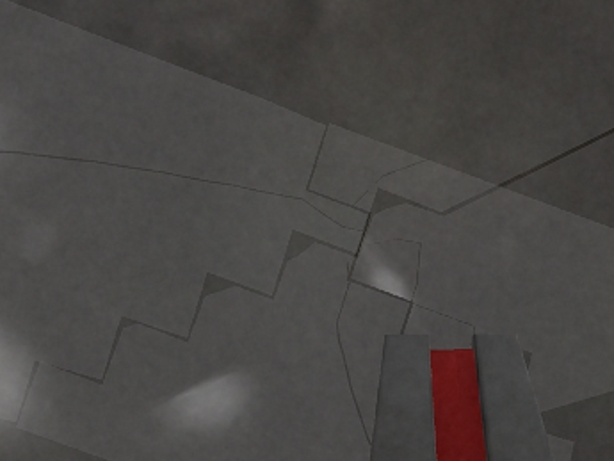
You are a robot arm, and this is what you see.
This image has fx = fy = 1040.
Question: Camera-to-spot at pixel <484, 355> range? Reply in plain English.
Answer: The spot at pixel <484, 355> has a depth from the camera of 107 mm.

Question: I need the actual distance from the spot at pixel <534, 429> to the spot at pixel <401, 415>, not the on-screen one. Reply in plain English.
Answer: A string stretched from the spot at pixel <534, 429> to the spot at pixel <401, 415> would measure 13 mm.

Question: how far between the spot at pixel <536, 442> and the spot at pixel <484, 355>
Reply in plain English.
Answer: The distance of the spot at pixel <536, 442> from the spot at pixel <484, 355> is about 13 mm.

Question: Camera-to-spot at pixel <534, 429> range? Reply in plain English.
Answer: From the look of it, the spot at pixel <534, 429> is 97 mm from the camera.

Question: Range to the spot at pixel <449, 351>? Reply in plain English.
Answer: The depth at the spot at pixel <449, 351> is 109 mm.

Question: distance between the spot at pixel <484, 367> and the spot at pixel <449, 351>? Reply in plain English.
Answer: The distance from the spot at pixel <484, 367> to the spot at pixel <449, 351> is 5 mm.

